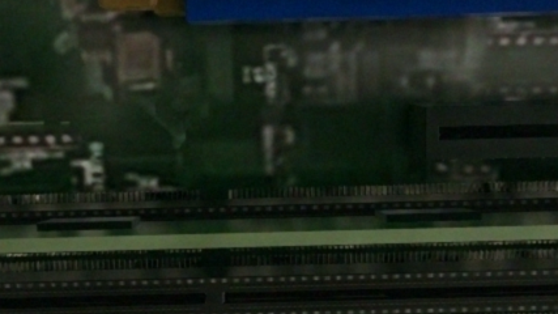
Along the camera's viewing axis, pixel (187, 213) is 4.8 inches out.
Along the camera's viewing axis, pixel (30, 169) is 5.0 inches out.
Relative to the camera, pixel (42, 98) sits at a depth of 4.9 inches.
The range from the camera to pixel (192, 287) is 4.8 inches.
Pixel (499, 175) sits 5.1 inches from the camera.
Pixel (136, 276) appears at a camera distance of 4.9 inches.
